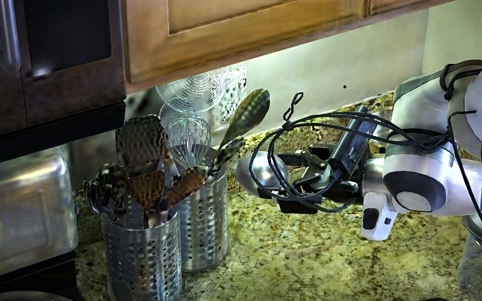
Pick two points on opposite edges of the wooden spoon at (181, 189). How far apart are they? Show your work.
Actual span ≈ 10.5 cm
Edge pixels: (158, 213), (206, 166)
Span in pixels = √((206 − 158)² + (213 − 166)²) = 67 px
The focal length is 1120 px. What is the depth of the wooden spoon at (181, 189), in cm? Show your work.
Distance = focal length × actual span / span in pixels = 1120 × 10.5 / 67 = 175.5 cm
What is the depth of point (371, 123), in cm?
167.4
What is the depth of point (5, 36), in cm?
114.8
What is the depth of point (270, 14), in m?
1.460
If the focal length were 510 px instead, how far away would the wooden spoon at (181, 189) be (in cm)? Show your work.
Distance = focal length × actual span / span in pixels = 510 × 10.5 / 67 = 79.9 cm
